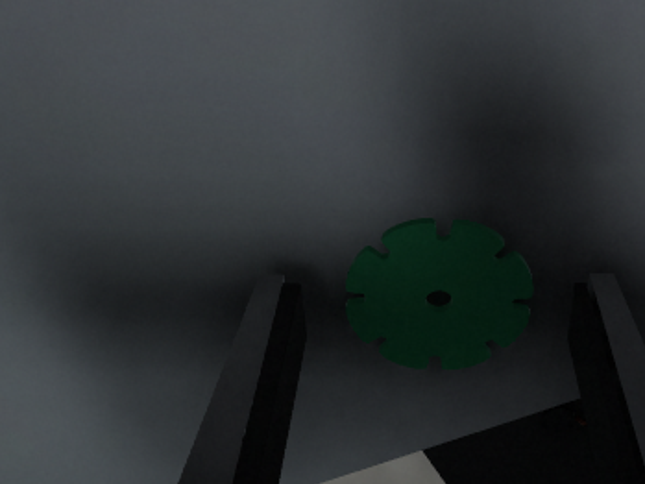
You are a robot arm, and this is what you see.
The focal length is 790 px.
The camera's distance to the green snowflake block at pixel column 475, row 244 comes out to 13 cm.
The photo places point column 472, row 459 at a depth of 70 cm.
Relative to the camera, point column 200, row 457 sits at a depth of 10 cm.
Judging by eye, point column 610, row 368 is 11 cm from the camera.
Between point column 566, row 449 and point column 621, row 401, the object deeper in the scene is point column 566, row 449.
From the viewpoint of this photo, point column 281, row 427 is 12 cm away.
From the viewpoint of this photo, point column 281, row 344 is 12 cm away.
